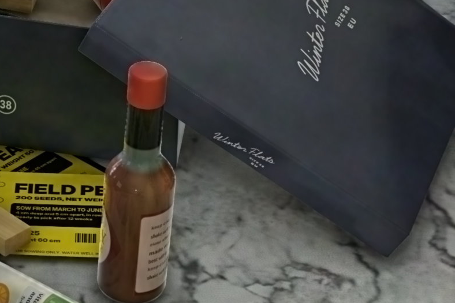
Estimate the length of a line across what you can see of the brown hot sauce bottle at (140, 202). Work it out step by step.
True size ≈ 4.8 cm
Opposite edges: (102, 199), (173, 206)
Size in the image = √((173 − 102)² + (206 − 199)²) = 71 px
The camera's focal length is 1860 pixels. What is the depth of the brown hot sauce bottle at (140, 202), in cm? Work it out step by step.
Distance from the camera = focal length × true size / size in the image = 1860 × 4.8 / 71 = 125.7 cm
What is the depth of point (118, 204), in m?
1.25
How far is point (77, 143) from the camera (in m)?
1.43
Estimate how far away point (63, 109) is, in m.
1.41
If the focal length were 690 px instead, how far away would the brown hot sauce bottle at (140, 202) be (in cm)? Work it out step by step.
Distance from the camera = focal length × true size / size in the image = 690 × 4.8 / 71 = 46.6 cm
